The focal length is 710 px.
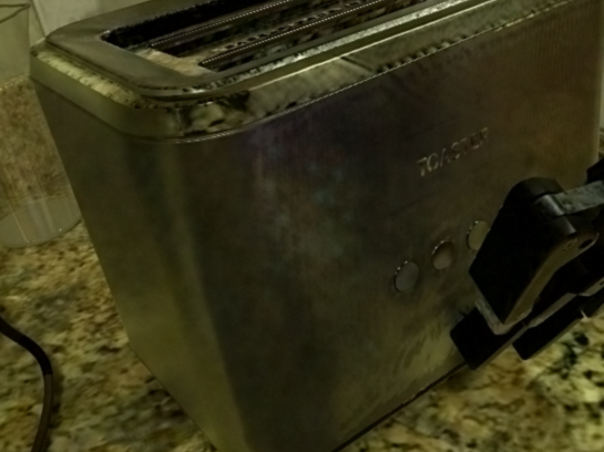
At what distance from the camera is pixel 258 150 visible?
25.4 centimetres

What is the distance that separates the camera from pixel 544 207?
0.794 feet

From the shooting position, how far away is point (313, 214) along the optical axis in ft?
0.910

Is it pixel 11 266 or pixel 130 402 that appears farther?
pixel 11 266

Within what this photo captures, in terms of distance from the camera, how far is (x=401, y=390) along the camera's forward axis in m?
0.347

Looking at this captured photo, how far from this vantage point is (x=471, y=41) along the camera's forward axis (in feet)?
0.970

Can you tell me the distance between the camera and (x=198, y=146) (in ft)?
0.813

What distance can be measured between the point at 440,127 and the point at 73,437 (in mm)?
263

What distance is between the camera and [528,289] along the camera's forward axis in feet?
0.844

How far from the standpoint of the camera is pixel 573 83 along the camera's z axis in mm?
346

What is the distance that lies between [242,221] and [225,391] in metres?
0.088

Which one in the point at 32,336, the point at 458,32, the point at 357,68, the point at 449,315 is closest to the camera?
the point at 357,68

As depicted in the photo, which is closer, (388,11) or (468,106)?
(468,106)

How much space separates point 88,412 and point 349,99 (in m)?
0.256

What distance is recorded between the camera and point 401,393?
0.348 metres

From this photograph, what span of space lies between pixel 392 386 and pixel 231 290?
0.109m

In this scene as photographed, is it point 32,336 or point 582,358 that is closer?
point 582,358

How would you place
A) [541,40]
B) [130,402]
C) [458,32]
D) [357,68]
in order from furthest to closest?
[130,402] → [541,40] → [458,32] → [357,68]

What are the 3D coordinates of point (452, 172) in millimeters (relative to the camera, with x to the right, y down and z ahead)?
(67, -24, 316)

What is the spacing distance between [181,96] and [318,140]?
0.052 metres

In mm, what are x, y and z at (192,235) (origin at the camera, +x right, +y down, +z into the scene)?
(-41, 4, 268)

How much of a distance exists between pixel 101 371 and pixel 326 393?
0.614ft

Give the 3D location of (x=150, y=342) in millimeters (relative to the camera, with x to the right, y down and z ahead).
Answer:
(-80, 61, 374)
